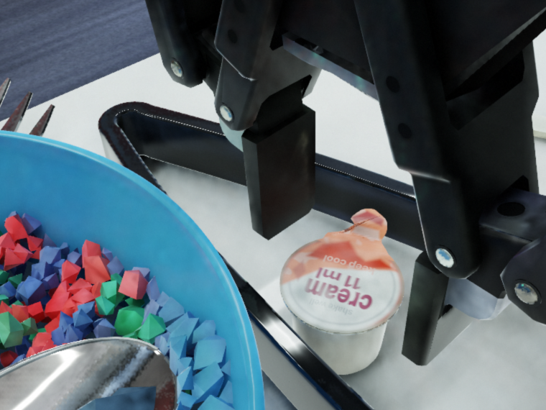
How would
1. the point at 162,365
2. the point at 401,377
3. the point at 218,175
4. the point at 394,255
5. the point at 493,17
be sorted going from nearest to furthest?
the point at 493,17, the point at 162,365, the point at 401,377, the point at 394,255, the point at 218,175

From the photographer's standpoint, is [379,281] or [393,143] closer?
[393,143]

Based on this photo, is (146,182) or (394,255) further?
(394,255)

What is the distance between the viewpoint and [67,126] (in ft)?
0.962

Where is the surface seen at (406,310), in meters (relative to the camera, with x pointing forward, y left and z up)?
(0.219, -0.043, -0.034)

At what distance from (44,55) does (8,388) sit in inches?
77.84

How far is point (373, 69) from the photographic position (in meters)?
0.119

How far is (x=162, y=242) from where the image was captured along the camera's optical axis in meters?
0.163

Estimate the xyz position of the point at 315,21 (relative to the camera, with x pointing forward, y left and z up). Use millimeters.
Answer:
(133, -8, 36)

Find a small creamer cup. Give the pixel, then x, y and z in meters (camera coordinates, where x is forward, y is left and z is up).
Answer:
[358,270], at (0.195, -0.024, -0.018)

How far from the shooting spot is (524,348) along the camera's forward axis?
208 mm

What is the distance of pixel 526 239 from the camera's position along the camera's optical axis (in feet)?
0.407

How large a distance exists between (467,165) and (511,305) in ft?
0.364

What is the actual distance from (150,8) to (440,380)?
0.131m

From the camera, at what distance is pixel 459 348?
20.8 cm

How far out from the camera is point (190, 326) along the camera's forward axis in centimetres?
14.8

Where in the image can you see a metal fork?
[14,121]

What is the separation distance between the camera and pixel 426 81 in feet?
0.372

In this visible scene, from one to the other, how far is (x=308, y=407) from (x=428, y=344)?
0.038m
